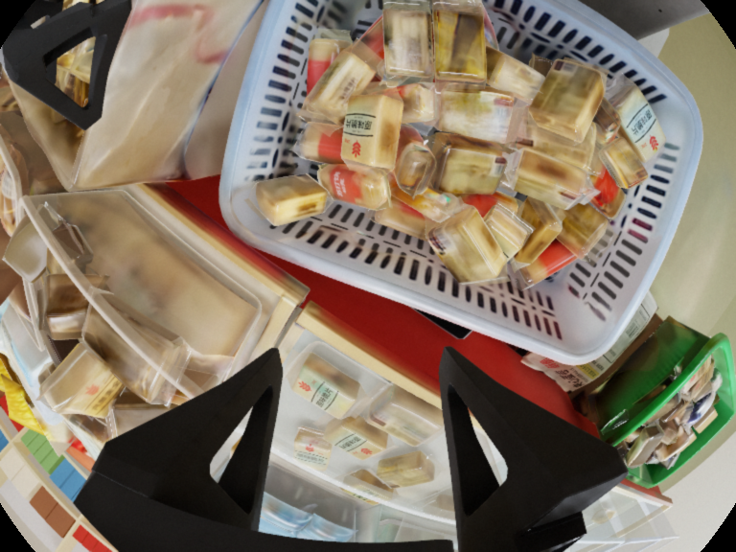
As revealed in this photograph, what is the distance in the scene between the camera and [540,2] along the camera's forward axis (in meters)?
0.148

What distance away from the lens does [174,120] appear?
0.681 feet

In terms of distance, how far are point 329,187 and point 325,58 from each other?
142mm

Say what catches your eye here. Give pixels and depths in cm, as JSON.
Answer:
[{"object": "clear bin", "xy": [112, 259], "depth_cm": 18.3}, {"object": "yellow wrapped snack", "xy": [558, 117], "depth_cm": 18.3}, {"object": "green plastic basket", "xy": [682, 341], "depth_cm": 28.4}]

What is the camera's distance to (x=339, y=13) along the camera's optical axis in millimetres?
241

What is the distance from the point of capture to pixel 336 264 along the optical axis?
0.895ft

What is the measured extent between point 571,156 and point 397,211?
19.1 cm

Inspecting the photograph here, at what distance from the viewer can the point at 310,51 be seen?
0.796 feet

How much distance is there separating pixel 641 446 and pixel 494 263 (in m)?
0.463

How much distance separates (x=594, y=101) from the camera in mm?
168

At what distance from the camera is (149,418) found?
17.4cm

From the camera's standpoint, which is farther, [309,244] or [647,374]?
[647,374]

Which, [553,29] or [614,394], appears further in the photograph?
[614,394]

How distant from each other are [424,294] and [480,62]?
0.696 feet

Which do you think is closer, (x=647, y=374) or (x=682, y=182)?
(x=682, y=182)

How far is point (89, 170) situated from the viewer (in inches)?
6.26

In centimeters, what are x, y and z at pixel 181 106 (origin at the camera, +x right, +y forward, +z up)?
(-16.9, 20.3, 15.3)

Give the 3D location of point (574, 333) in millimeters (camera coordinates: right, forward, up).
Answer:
(235, 278, -66)
